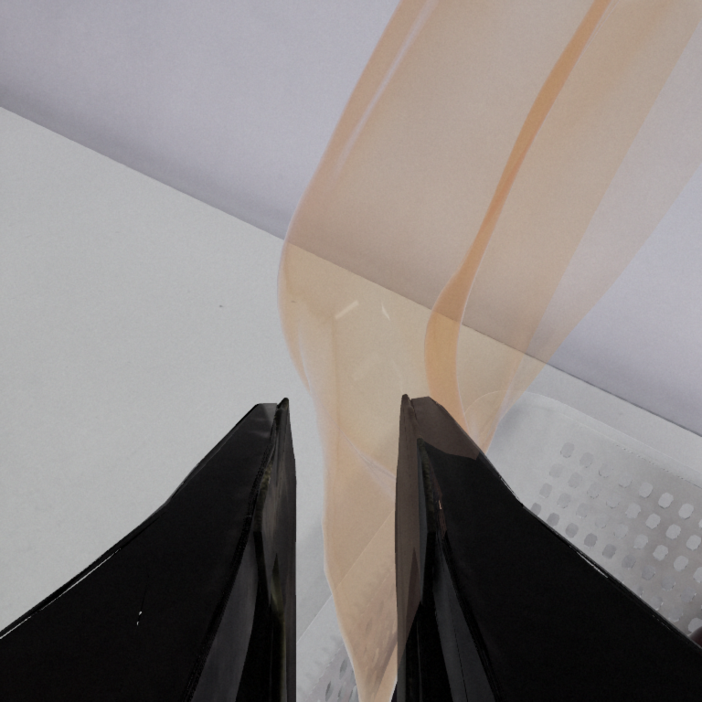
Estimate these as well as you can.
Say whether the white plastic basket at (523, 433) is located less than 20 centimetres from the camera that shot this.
No.

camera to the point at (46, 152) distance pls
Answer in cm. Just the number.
76.5

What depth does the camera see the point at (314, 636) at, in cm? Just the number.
27.0

